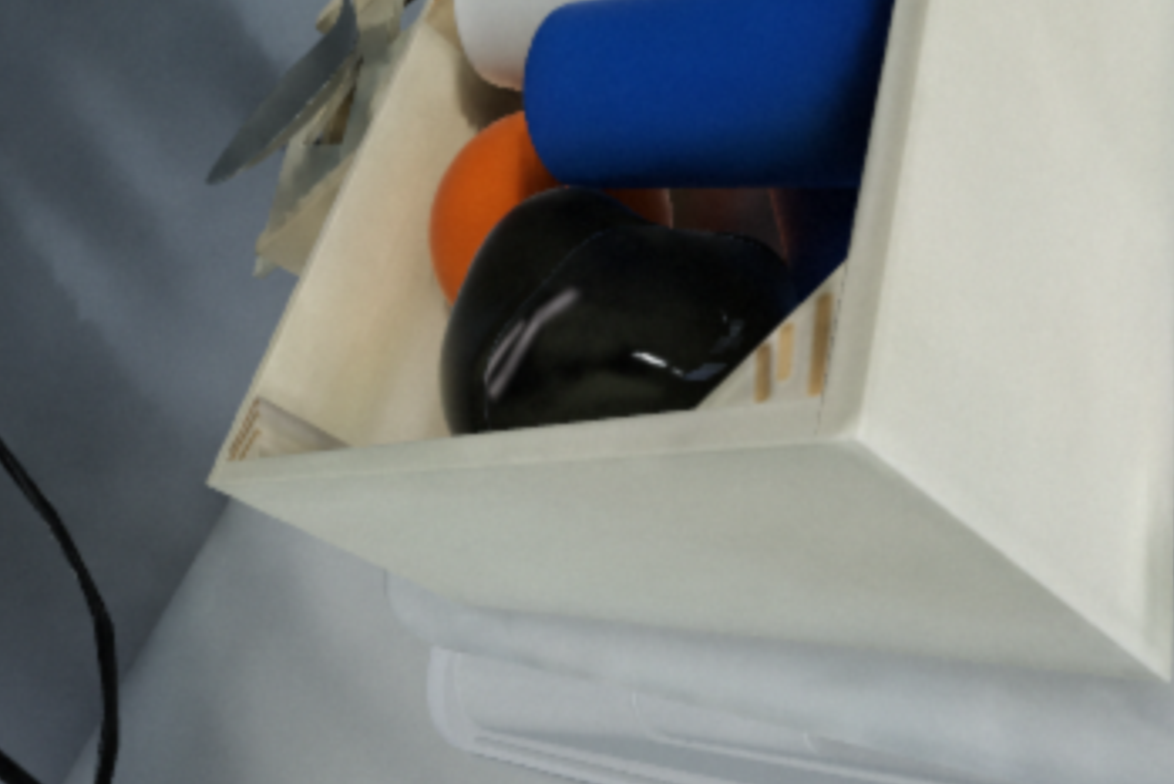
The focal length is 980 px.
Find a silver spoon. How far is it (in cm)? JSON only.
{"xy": [307, 92], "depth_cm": 35.2}
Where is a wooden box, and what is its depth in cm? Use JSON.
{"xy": [1034, 442], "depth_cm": 9.4}
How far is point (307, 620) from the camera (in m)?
0.527
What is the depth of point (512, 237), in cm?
14.7
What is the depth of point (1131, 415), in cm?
11.0
